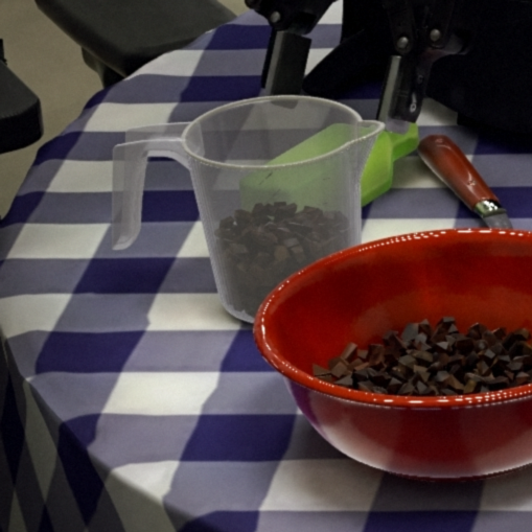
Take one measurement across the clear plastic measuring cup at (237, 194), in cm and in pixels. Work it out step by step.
True size ~ 9.4 cm
Endpoints: (218, 291), (257, 97)
Apparent size = sqrt((257 - 218)**2 + (291 - 97)**2) = 198 px
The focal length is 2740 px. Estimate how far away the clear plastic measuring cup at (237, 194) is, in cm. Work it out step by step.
Depth = focal length * true size / apparent size = 2740 * 9.4 / 198 = 130.1 cm
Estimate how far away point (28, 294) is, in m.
1.31
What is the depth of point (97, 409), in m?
1.19
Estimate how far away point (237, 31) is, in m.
1.62
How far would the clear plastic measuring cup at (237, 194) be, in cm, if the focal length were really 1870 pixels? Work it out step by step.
Depth = focal length * true size / apparent size = 1870 * 9.4 / 198 = 88.8 cm
